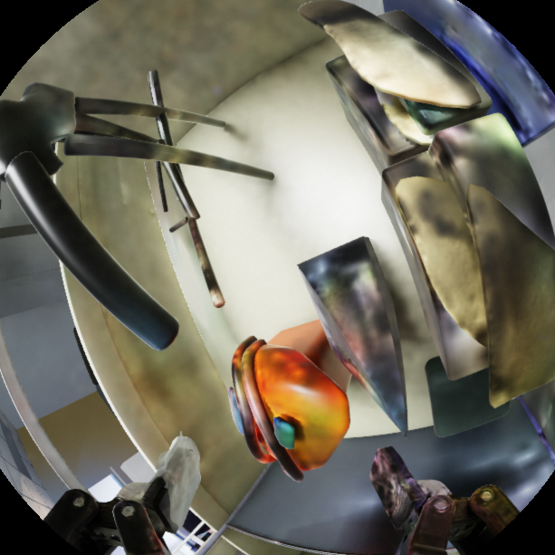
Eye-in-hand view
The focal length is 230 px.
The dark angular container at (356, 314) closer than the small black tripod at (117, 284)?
no
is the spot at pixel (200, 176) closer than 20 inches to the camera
yes
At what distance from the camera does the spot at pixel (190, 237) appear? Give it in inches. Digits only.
10.8
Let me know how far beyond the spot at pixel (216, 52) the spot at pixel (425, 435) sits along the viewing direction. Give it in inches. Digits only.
1.1
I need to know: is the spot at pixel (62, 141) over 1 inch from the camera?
yes
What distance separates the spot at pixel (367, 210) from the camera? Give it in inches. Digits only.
7.4
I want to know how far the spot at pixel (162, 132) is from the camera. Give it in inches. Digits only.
5.1
